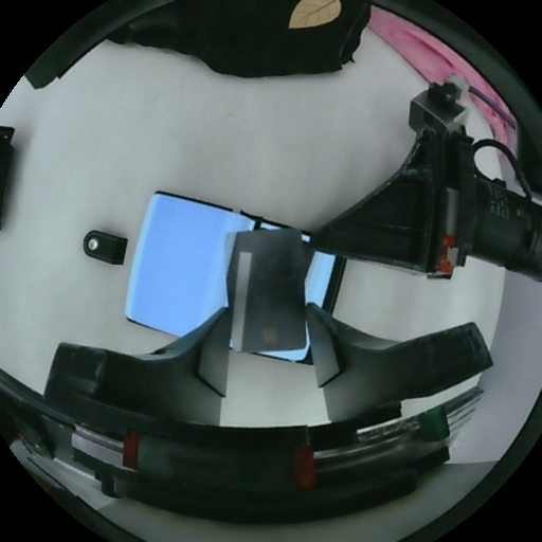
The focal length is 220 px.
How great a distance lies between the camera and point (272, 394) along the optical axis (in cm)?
17.3

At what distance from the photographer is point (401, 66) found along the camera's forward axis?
6.89 inches

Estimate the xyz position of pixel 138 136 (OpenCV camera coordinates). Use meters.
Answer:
(-0.112, -0.114, 0.135)

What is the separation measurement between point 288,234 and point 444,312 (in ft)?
0.738

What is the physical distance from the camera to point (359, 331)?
85mm

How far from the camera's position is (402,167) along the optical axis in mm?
110

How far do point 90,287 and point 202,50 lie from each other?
0.775 feet

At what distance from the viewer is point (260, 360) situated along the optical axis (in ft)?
0.553

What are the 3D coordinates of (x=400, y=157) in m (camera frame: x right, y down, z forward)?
(0.137, -0.120, 0.179)

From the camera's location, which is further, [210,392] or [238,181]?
[238,181]

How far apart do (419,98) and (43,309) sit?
1.271ft

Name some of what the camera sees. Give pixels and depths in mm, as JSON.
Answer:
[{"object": "dark grey card", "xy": [254, 283], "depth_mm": 148}]

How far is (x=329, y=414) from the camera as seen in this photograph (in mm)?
99

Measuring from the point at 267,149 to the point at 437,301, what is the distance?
244mm

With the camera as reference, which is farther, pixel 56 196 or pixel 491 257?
pixel 56 196

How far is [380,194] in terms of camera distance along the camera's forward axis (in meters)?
0.127

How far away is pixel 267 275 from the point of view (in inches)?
5.80

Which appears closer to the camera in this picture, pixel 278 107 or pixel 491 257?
pixel 491 257
